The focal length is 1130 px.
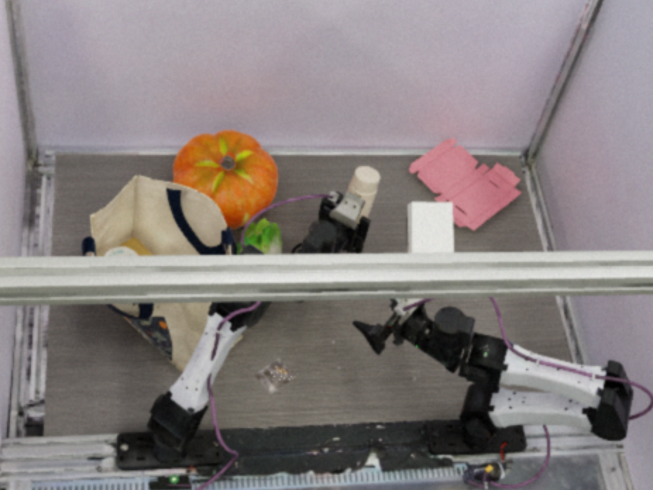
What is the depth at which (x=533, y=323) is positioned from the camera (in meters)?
2.490

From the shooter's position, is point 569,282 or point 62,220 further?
point 62,220

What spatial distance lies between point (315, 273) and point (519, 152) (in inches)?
63.69

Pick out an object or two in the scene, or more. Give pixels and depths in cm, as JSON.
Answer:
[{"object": "pink unfolded box", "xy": [444, 173], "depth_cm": 269.9}]

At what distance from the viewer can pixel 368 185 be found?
7.617 feet

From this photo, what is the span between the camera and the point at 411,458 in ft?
7.411

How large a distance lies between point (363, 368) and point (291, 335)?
166mm

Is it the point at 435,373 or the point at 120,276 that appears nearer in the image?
the point at 120,276

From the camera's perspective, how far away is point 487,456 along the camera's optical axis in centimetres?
228.4

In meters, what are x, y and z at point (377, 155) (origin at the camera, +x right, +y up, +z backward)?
(0.122, 0.215, -2.715)

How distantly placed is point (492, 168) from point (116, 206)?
0.946 metres

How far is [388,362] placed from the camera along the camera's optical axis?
7.824 feet

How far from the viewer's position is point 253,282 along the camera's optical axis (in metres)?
1.266

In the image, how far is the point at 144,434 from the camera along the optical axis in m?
2.194

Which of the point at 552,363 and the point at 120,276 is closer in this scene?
the point at 120,276

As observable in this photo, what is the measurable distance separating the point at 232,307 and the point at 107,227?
1.475 ft

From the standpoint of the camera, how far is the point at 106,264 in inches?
49.41

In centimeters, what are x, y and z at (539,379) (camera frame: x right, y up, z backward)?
(38.1, -24.1, -202.3)
